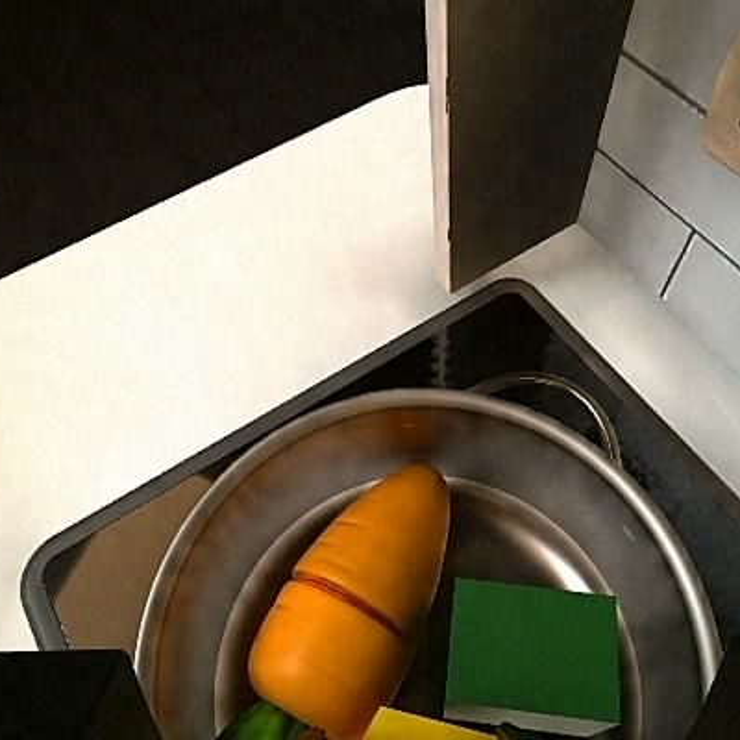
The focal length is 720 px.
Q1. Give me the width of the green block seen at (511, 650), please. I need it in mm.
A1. Best guess: 37mm.

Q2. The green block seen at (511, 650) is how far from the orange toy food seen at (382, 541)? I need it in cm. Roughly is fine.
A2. Around 4cm.

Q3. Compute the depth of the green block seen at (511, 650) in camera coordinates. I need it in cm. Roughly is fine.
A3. Looks like 16cm.

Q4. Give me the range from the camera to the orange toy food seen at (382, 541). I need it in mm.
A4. Estimated at 179mm.

